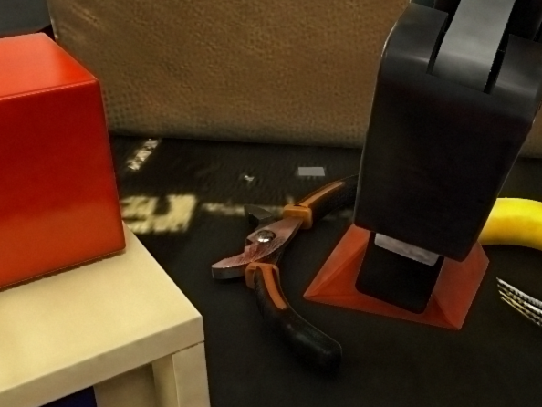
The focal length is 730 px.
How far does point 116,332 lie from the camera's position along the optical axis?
0.536 feet

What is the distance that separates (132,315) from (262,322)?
0.732 feet

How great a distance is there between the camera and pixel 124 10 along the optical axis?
552 mm

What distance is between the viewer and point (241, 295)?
0.409 metres

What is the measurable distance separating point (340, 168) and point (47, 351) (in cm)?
40.1

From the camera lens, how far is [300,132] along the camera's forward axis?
0.574 m

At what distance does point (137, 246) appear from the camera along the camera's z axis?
19.4 cm

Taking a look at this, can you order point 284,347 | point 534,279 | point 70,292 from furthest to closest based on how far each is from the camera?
point 534,279 → point 284,347 → point 70,292

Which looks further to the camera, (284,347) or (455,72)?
(284,347)

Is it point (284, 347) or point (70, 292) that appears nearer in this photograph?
point (70, 292)

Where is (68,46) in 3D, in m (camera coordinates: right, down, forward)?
(-0.154, -0.121, 0.576)

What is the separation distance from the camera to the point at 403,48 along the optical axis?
0.116m

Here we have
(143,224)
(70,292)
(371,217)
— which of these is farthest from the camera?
(143,224)

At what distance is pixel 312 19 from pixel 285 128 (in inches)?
3.55

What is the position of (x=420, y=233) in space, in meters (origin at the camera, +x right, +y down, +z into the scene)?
(0.032, 0.006, 0.154)

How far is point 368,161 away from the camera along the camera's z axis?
139 mm

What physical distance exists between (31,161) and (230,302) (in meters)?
0.245

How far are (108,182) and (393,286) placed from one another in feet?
0.270

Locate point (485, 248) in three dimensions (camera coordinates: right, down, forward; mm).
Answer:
(132, 28, 438)

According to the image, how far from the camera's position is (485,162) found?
0.409ft

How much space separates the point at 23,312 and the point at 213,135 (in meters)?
0.427

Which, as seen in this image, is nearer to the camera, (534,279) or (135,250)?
(135,250)

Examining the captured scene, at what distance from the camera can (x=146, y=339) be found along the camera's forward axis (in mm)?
162
